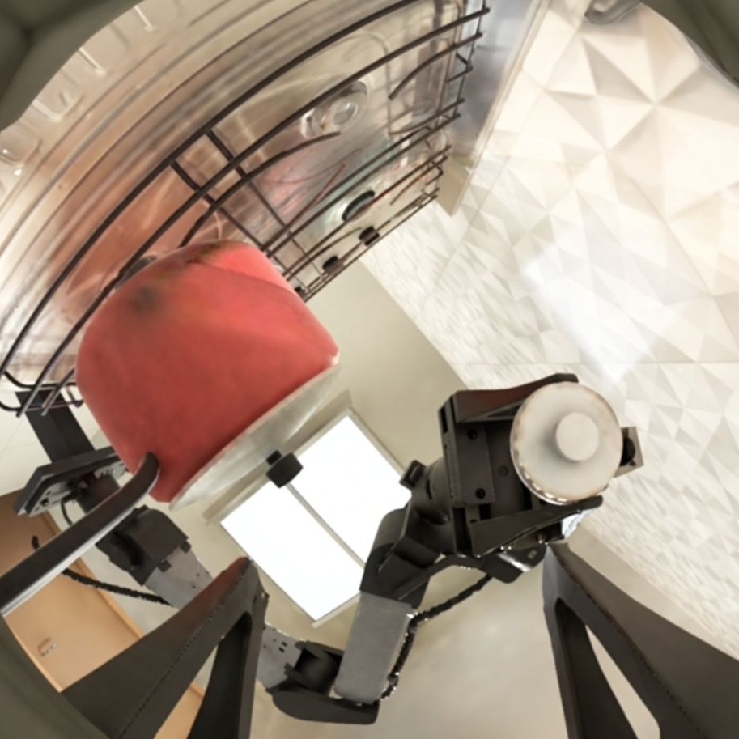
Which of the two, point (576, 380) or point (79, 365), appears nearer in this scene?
point (576, 380)

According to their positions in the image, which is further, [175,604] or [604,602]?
[175,604]

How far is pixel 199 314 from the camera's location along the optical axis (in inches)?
8.99

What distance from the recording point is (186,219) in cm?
29.8

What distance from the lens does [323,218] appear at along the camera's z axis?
0.500 metres

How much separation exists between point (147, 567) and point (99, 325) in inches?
11.99

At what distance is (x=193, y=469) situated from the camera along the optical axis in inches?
8.91

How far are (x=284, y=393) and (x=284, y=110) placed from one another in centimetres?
21.5

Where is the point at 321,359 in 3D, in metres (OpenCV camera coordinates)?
(-0.032, -0.007, 0.272)

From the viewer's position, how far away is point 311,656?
406 mm

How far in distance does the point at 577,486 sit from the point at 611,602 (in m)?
0.104

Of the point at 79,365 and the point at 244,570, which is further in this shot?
the point at 79,365

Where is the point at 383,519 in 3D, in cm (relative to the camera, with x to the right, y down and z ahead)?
(1.2, 14.2, 36.6)

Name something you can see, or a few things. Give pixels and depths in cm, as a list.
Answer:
- pot lid (289, 412): 25.2 cm
- dark metal grate (99, 231): 20.3 cm

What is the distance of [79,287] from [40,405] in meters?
0.107

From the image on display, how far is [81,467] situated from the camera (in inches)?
14.88

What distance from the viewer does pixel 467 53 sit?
315 mm

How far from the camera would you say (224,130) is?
0.783 ft
